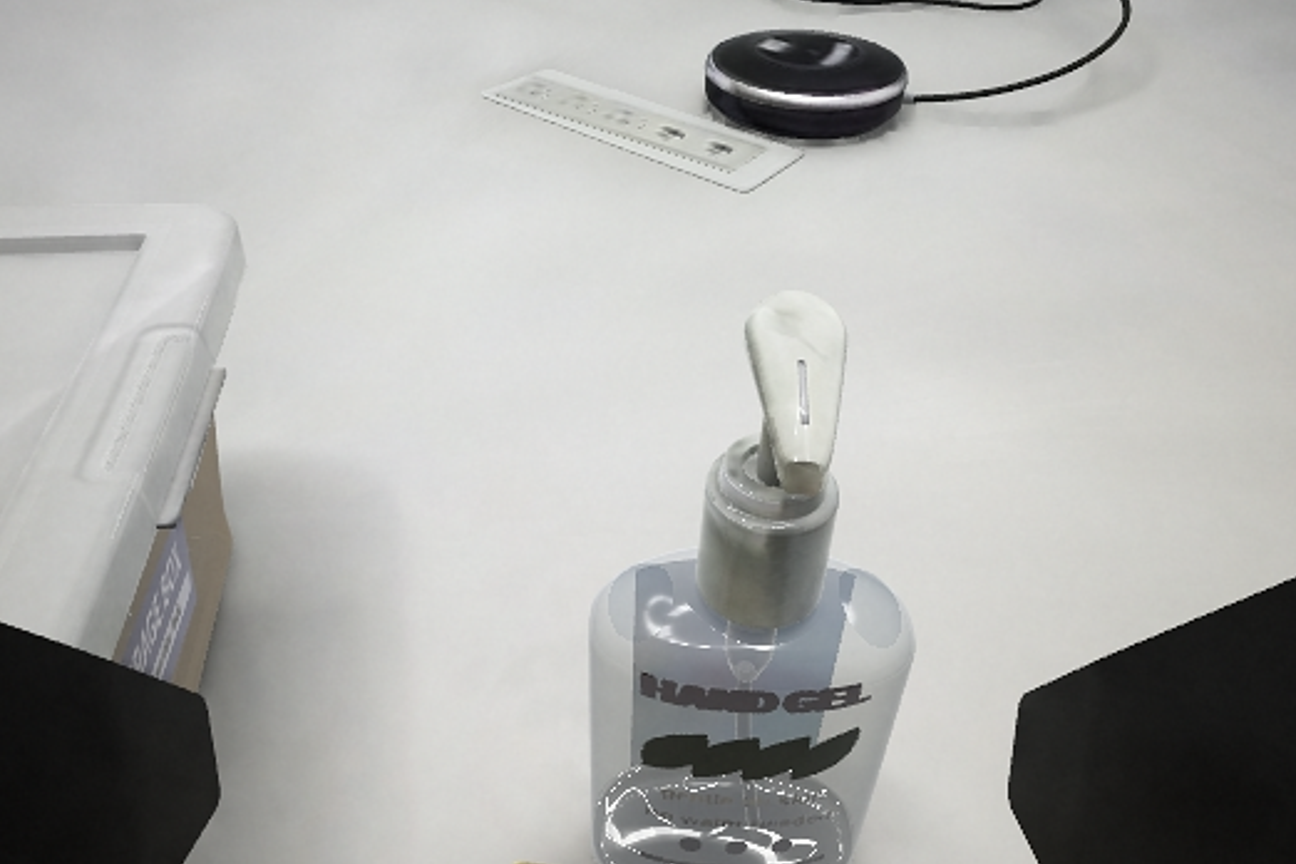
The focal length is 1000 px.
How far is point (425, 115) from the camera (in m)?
0.666
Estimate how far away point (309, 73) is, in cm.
71.8
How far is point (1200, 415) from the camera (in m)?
0.438
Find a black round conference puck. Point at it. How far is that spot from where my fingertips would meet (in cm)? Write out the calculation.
Where the fingertips would meet: at (613, 742), depth ≈ 9.3 cm
Black round conference puck: at (758, 98), depth ≈ 63.7 cm
Forward = object depth − fingertip depth = 63.7 − 9.3 = 54.4 cm
Right of the fingertips ≈ 7.1 cm
Down from the fingertips ≈ -23.2 cm
Total distance = √(forward² + right² + down²) = √(54.4² + 7.1² + (-23.2)²) = 59.6 cm
